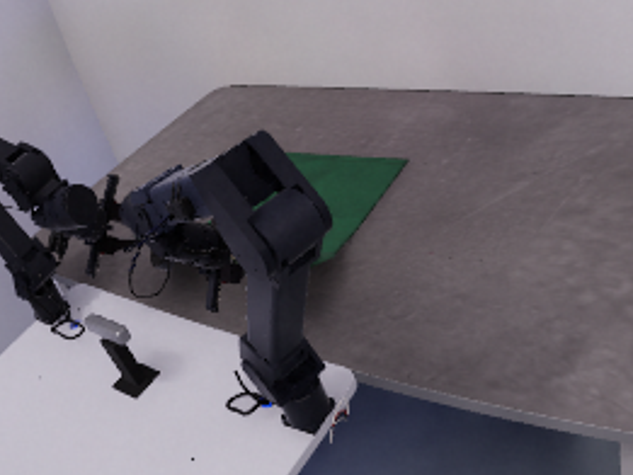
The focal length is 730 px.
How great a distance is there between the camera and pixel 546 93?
4.730 ft

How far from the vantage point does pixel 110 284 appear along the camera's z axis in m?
1.357

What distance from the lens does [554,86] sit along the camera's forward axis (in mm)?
1420

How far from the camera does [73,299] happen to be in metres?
1.336

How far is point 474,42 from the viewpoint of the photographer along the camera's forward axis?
146.3cm

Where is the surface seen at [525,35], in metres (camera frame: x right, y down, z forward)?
(0.415, -0.403, 1.383)

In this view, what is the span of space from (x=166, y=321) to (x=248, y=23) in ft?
2.963

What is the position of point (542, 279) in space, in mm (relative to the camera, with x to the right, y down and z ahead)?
(323, 66, 1025)

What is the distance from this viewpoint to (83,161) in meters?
2.493

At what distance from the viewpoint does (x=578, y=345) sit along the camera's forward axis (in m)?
0.906

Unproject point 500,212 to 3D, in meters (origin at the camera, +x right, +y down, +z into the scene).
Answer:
(0.303, -0.040, 1.182)

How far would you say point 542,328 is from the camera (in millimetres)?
952

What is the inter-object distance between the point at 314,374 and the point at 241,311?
30.2 cm

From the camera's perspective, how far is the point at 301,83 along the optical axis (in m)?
1.827
